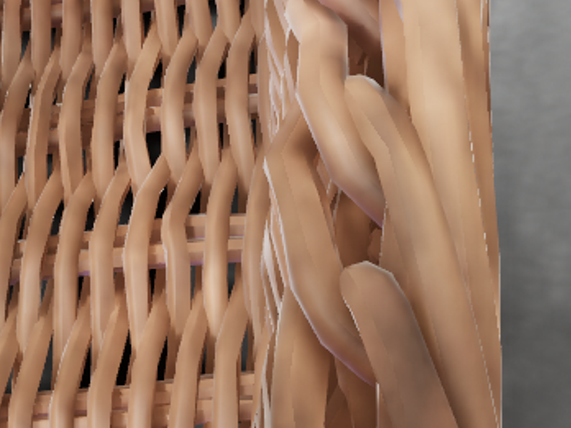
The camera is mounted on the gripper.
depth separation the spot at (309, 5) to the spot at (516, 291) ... 50mm
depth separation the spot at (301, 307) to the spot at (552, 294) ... 57mm
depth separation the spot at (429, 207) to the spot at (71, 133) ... 79mm
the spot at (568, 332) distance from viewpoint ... 122mm
